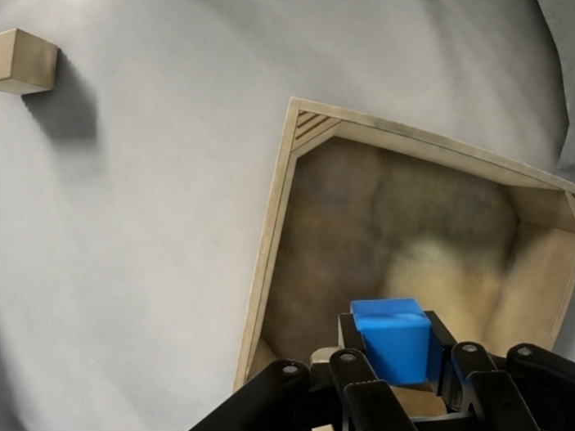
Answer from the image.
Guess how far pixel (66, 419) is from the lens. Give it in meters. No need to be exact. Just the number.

0.22

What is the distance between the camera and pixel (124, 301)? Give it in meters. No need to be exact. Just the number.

0.21

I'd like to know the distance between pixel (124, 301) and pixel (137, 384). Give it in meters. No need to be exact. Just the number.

0.05

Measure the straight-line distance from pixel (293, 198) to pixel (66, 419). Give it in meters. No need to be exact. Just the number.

0.22

